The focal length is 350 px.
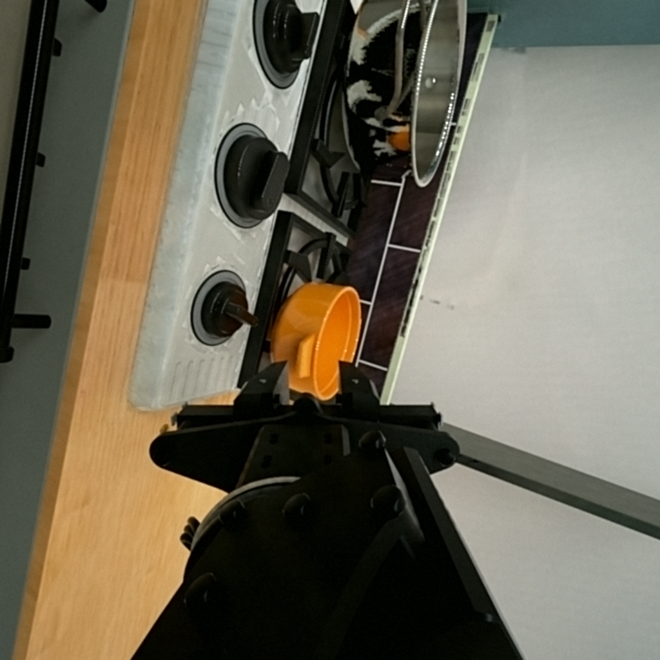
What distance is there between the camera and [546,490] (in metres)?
0.294

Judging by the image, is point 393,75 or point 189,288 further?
point 393,75

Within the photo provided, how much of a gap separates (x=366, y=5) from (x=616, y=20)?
289 mm

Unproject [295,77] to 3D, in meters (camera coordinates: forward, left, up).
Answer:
(0.233, 0.023, 0.167)

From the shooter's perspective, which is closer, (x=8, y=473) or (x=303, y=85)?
(x=8, y=473)

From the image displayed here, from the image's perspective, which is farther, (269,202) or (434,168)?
(434,168)

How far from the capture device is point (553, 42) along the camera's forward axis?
0.388 m

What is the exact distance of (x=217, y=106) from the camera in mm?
186

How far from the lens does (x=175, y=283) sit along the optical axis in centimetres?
19.6

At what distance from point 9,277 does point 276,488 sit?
175mm

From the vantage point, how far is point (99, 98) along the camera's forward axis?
0.558ft

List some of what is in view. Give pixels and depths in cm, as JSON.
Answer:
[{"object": "silver metal pot", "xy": [399, 62], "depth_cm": 21.3}]

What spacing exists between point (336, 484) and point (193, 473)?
0.084 m

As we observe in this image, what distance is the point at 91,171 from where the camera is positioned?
17.2 centimetres

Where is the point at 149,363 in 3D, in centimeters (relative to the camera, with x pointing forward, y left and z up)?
(20.1, 10.3, -1.9)

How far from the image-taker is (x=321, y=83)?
0.798 ft

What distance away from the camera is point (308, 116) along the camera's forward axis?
0.811 feet

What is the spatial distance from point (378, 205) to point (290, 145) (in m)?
0.187
